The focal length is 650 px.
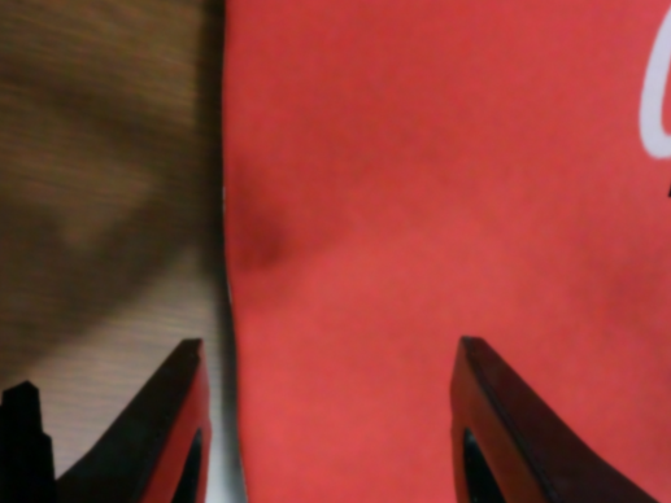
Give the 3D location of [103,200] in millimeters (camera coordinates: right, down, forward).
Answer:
(-48, -11, 135)

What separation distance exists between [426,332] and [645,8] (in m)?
0.104

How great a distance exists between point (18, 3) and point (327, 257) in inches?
3.14

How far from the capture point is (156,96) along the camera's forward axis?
0.139 metres

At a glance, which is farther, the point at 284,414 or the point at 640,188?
the point at 640,188

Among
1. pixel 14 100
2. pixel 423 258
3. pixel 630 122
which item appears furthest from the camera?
pixel 630 122

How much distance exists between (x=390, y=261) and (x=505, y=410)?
6.4 centimetres

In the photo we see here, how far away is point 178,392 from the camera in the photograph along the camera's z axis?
0.304 feet

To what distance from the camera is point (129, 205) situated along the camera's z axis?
0.138 meters

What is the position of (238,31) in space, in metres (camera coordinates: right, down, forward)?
(-0.021, -0.047, 0.138)

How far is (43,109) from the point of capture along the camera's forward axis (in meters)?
0.129

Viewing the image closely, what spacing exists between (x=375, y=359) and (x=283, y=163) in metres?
0.049

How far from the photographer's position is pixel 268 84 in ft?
0.455

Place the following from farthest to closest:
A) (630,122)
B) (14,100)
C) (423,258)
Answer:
1. (630,122)
2. (423,258)
3. (14,100)

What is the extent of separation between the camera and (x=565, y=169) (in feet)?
0.536

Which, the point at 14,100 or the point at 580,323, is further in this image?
the point at 580,323

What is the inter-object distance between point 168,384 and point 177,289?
0.169 ft

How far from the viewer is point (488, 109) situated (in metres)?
0.151

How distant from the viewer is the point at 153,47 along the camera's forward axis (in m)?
0.139

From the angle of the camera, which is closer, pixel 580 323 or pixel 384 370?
pixel 384 370

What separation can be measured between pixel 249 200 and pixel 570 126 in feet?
0.270

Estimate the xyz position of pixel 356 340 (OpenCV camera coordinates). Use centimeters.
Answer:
(0.5, 2.0, 14.8)

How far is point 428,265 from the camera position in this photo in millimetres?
150
